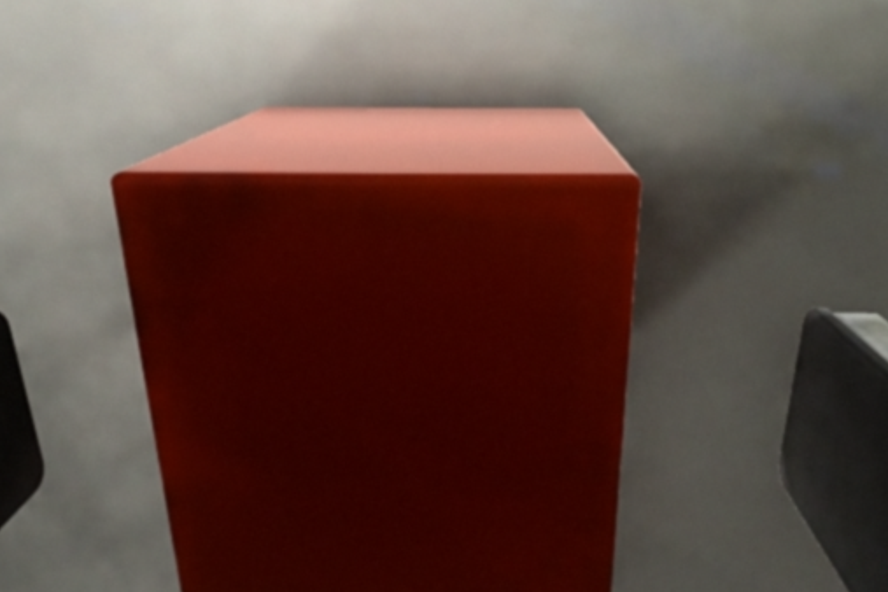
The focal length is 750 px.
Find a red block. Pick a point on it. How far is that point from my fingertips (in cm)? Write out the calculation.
Where the fingertips would meet: pixel (420, 344), depth ≈ 9.5 cm
Red block: pixel (401, 274), depth ≈ 7.1 cm
Ahead = object depth − fingertip depth = 7.1 − 9.5 = -2.4 cm
Right of the fingertips ≈ 0.0 cm
Down from the fingertips ≈ -0.9 cm
Total distance = √(ahead² + right² + down²) = √((-2.4)² + 0.0² + (-0.9)²) = 2.6 cm
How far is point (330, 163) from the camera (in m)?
0.07
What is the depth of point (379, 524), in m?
0.08
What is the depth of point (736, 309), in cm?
12.6
